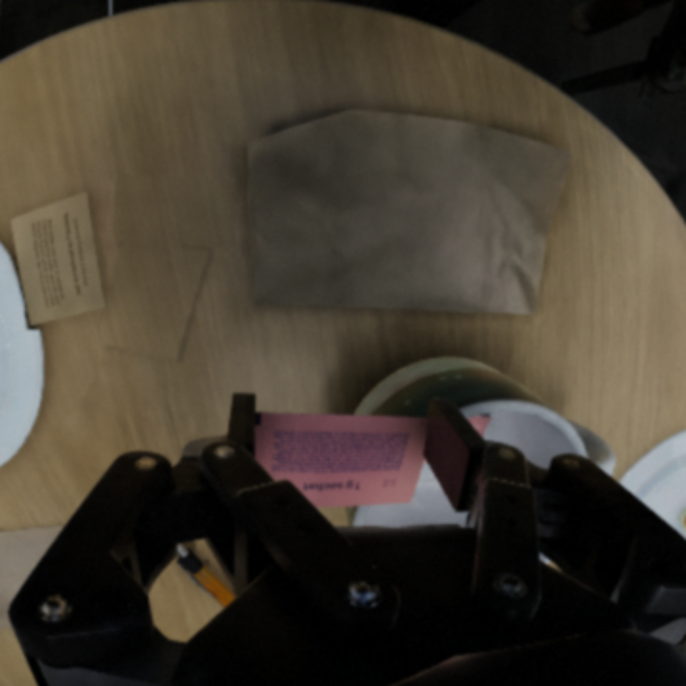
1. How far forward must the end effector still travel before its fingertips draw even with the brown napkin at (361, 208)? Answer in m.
0.102 m
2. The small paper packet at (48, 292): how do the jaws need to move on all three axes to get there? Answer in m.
0.140 m to the left; 0.028 m up; 0.101 m forward
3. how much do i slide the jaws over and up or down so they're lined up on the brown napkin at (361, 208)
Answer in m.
0.024 m to the right; 0.066 m up
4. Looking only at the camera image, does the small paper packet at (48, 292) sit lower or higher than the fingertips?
higher
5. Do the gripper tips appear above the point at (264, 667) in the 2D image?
yes
